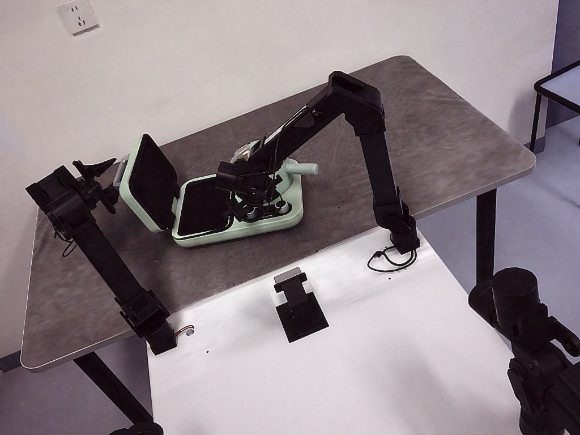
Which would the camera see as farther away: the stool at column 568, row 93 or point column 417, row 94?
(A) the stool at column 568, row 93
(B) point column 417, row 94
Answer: (A) the stool at column 568, row 93
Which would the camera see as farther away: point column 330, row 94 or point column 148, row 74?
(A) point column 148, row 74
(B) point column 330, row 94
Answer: (A) point column 148, row 74
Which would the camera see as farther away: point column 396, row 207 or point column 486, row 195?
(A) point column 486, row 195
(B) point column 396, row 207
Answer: (A) point column 486, row 195
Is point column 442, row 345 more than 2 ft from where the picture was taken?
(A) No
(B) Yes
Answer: (B) Yes
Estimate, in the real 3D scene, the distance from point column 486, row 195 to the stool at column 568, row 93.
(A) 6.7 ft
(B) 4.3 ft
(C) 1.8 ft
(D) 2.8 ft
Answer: (D) 2.8 ft
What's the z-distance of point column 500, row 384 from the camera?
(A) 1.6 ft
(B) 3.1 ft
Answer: (B) 3.1 ft
